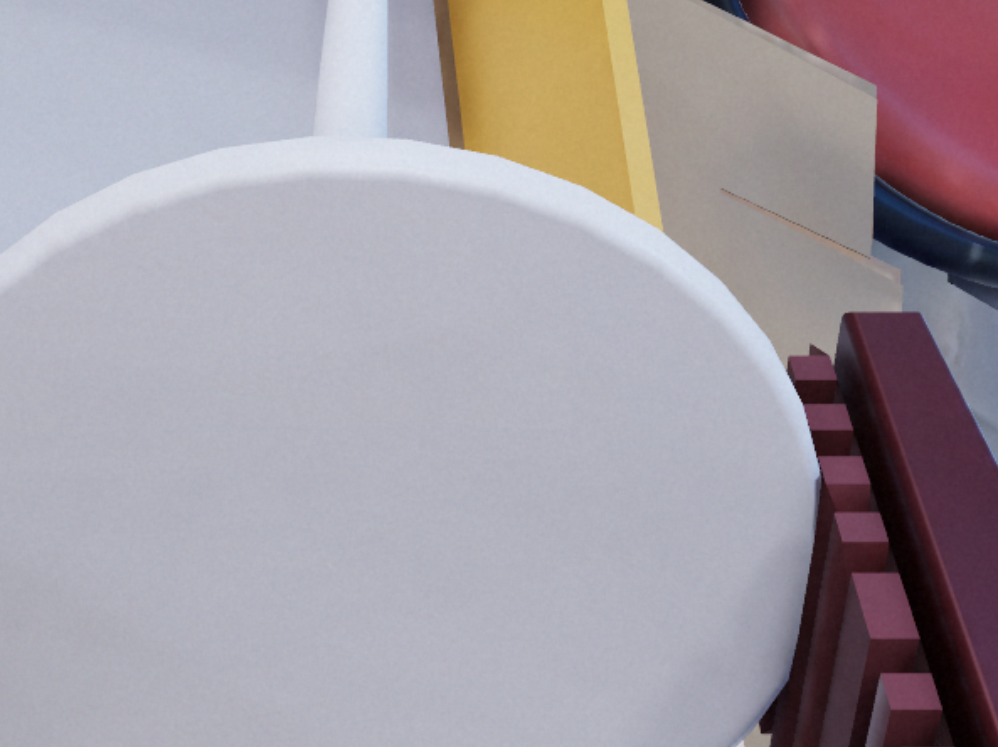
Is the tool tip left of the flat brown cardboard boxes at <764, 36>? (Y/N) Y
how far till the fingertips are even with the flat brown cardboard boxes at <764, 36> Roughly 272 millimeters ahead of the tips.
